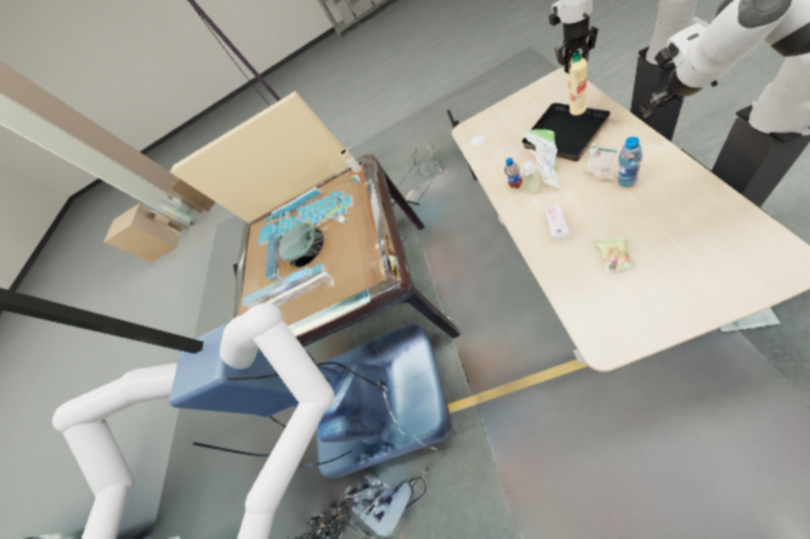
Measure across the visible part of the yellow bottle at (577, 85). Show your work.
Real size ≈ 19.6 cm
Opposite edges: (577, 62), (577, 115)
Size in the image = 115 − 62 = 53 px
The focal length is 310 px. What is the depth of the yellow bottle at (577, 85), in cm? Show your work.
Depth = focal length × real size / size in the image = 310 × 19.6 / 53 = 114.6 cm
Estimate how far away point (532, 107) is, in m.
1.581
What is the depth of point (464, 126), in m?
1.708
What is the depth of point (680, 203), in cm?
106.7
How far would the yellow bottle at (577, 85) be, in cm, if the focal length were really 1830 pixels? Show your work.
Depth = focal length × real size / size in the image = 1830 × 19.6 / 53 = 676.8 cm
